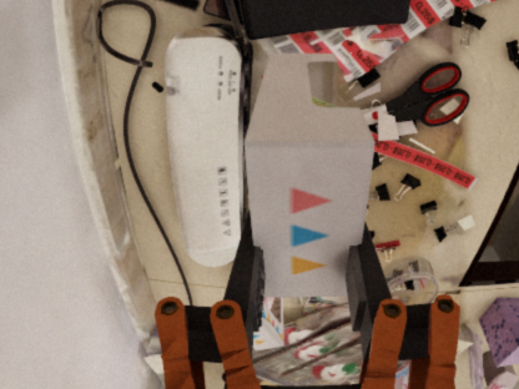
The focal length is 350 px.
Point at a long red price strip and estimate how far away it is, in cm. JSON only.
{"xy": [394, 146], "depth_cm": 44.2}
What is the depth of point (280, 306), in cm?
53.7
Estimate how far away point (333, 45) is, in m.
0.38
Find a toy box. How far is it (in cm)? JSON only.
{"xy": [323, 177], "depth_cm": 12.3}
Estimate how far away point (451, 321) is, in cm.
10.1
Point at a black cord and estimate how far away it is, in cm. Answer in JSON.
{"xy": [124, 1], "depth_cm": 33.6}
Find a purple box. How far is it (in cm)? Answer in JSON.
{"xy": [515, 318], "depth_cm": 60.1}
